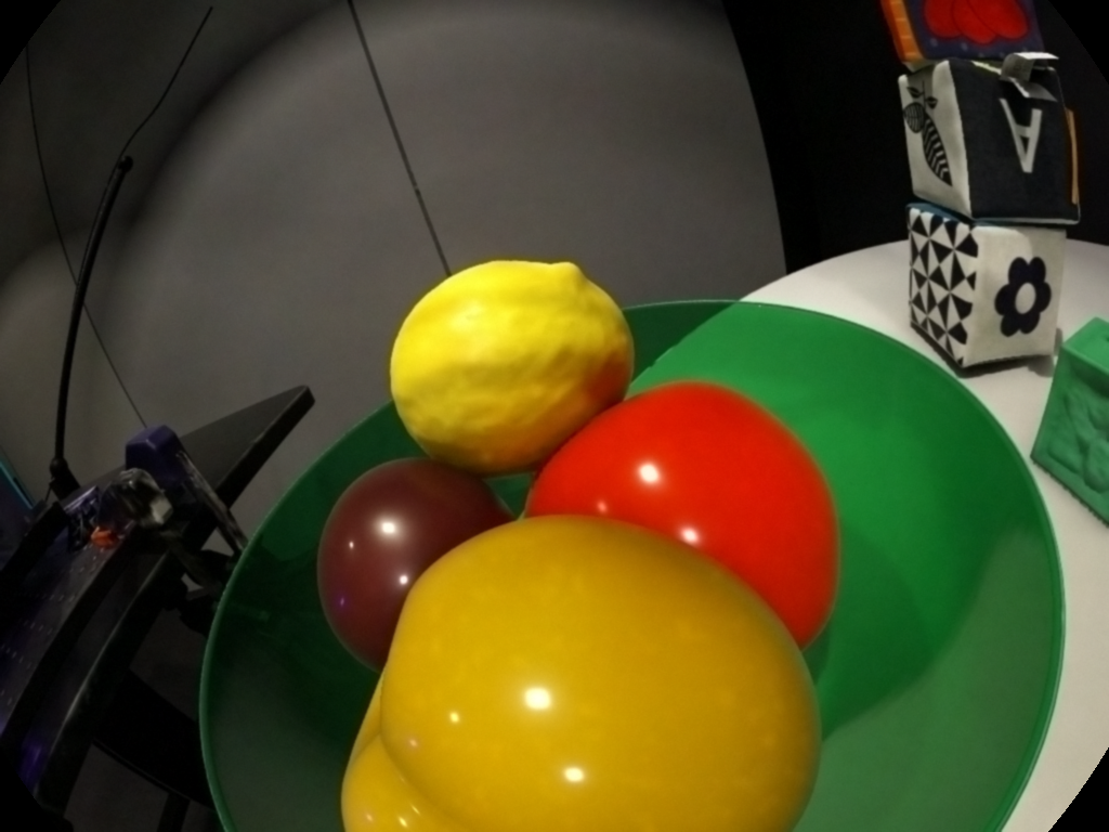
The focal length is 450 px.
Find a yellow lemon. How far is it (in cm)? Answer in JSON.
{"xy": [479, 389], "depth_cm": 8.6}
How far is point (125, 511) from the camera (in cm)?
14.8
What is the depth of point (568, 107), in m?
0.94
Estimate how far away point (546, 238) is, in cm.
108.9
